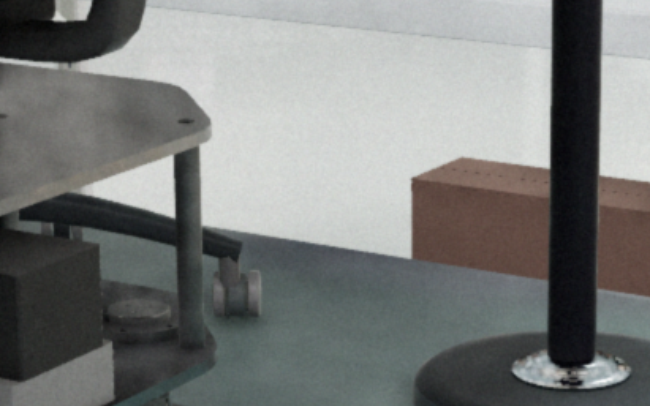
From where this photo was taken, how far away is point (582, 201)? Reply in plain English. From the viewpoint of this photo, point (582, 201) is 7.5 feet away.
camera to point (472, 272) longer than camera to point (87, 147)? yes
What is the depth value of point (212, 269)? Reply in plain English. The distance from the camera to point (212, 269) comes out to 9.3 feet.
